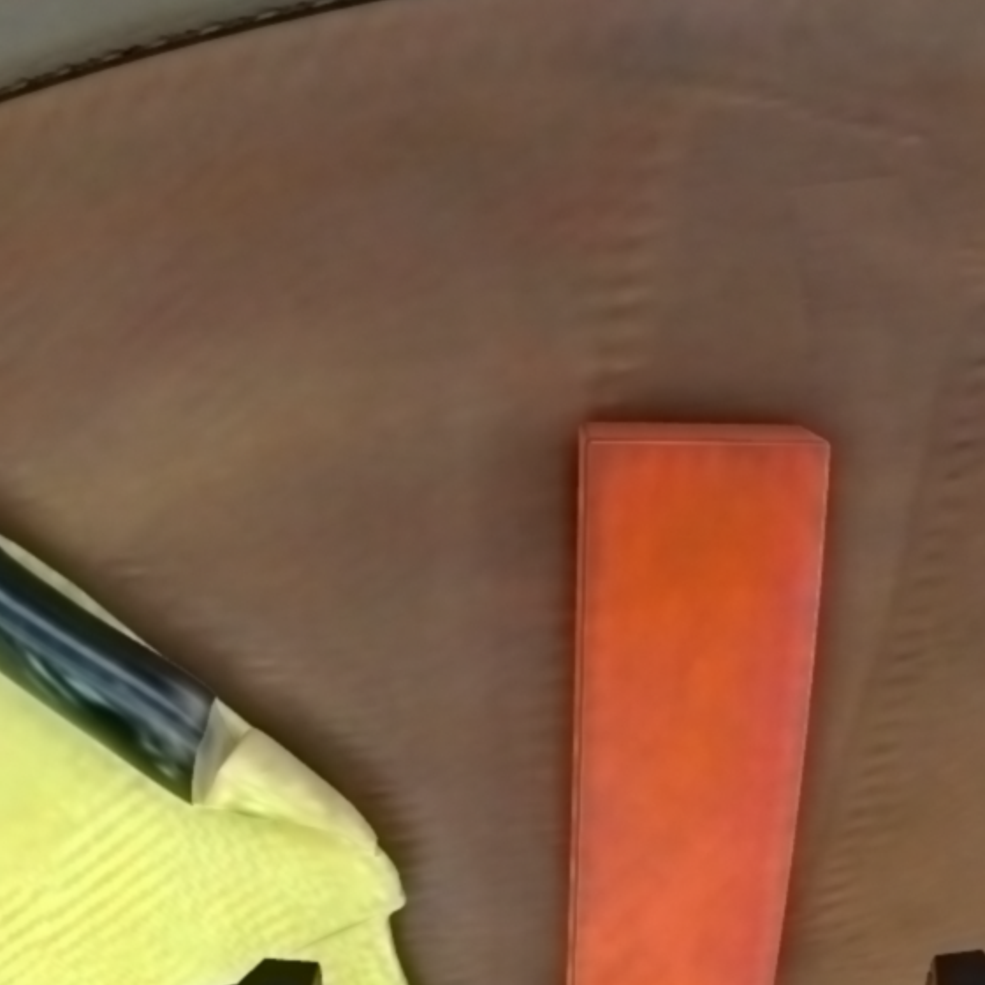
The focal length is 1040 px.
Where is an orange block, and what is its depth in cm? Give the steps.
Pixel: (681, 912)
Edges: (573, 735), (805, 740)
Size in the image = √((805 − 573)² + (740 − 735)²) = 232 px
Actual size ≈ 2.9 cm
Depth = focal length × actual size ÷ size in the image = 1040 × 2.9 ÷ 232 = 13.0 cm
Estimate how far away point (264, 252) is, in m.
0.123
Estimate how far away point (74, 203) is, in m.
0.122
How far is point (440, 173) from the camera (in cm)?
12.1
